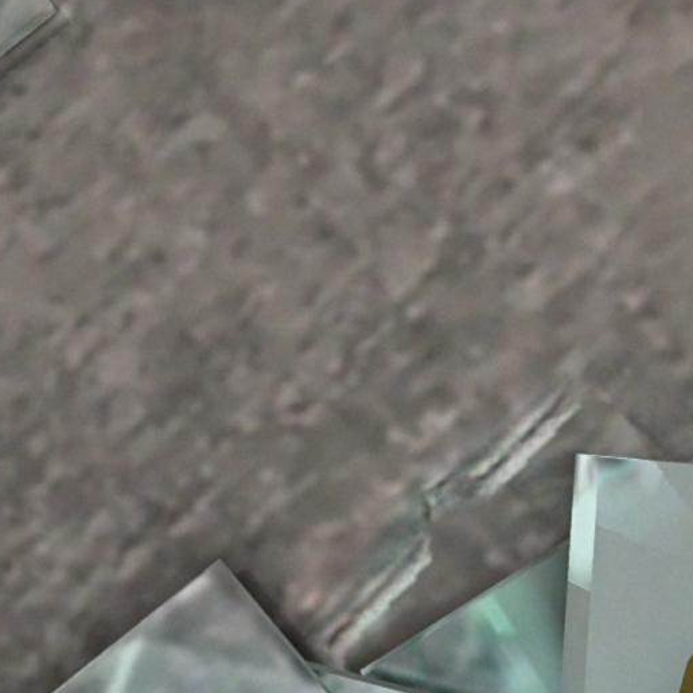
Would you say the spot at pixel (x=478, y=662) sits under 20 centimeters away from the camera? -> Yes
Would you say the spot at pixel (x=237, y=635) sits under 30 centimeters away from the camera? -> Yes
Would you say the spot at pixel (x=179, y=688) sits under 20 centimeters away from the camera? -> Yes
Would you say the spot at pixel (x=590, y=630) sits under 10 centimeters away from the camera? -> No
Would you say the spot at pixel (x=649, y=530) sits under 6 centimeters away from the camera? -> No
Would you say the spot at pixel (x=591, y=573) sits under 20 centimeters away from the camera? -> Yes
